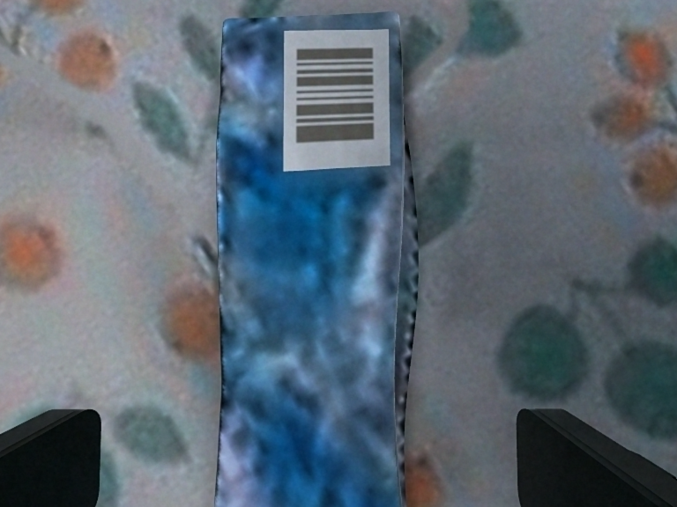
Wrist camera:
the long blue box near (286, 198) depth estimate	83 millimeters
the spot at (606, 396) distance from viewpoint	101 millimeters
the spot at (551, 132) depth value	105 millimeters
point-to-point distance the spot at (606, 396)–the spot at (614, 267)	42 millimeters
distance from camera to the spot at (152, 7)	107 millimeters
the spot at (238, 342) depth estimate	81 millimeters
